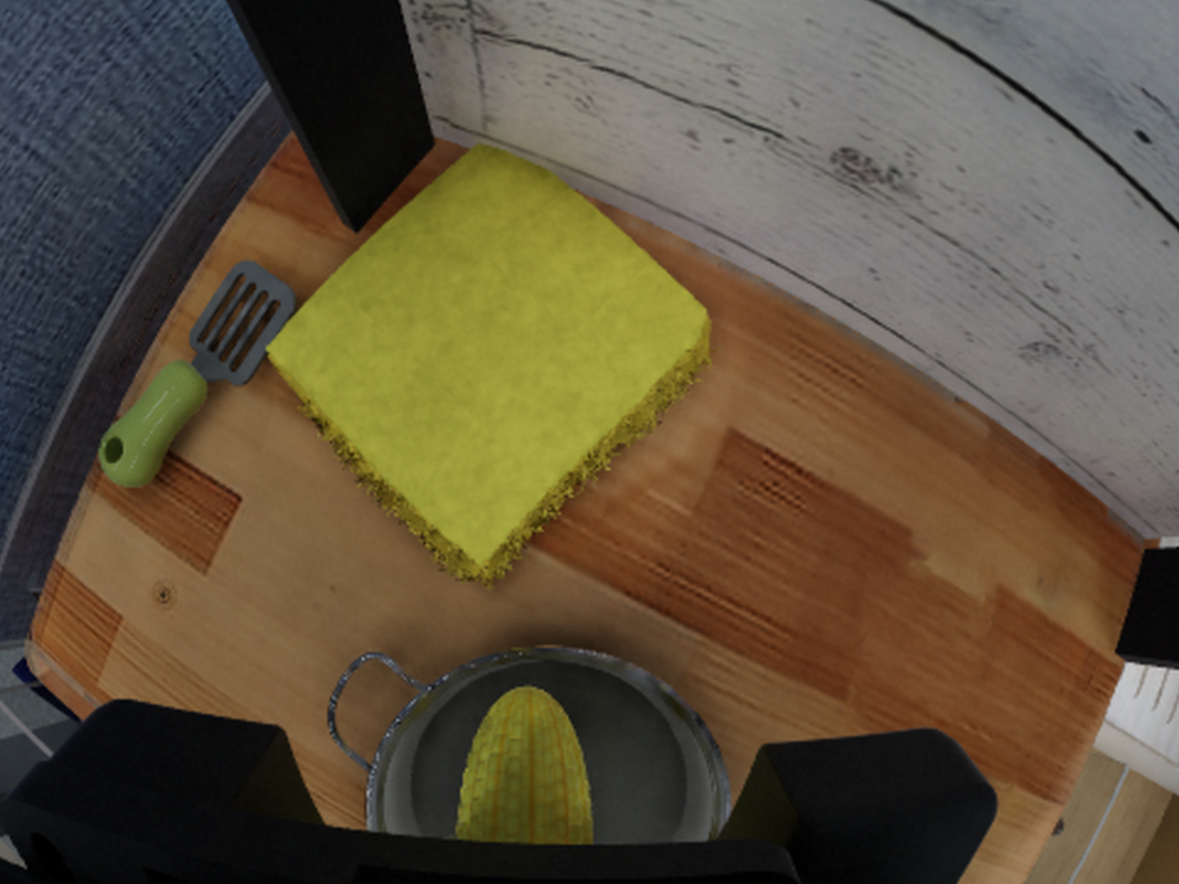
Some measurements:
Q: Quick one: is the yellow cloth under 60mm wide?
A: No.
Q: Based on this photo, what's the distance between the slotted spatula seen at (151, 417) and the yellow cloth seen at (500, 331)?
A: Approximately 117mm.
